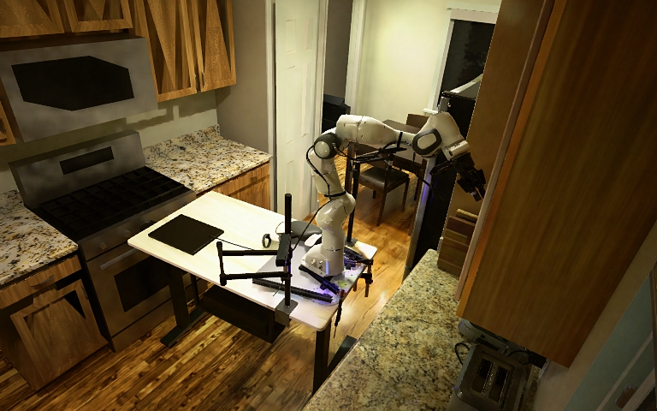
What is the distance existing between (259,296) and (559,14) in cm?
155.4

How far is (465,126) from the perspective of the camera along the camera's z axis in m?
1.854

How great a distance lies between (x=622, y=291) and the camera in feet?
2.675

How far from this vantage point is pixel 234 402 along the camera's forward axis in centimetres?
229.9

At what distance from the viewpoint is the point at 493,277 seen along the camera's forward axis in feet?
3.411

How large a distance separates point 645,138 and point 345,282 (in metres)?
1.408

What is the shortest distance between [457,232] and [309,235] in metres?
0.777

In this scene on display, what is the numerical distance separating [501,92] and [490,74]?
0.310 ft

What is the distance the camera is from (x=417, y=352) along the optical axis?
1.602 metres

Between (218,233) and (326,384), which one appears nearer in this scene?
(326,384)

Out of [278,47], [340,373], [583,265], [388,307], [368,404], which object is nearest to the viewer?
[583,265]

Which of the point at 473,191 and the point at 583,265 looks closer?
the point at 583,265

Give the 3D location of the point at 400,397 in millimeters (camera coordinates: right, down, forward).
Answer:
(264, 701, 1426)

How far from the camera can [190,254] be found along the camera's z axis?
2.066 m

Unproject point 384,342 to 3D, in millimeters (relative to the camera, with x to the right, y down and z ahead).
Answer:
(235, 572, 1637)

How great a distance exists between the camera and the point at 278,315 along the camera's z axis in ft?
5.872

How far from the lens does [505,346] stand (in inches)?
62.04
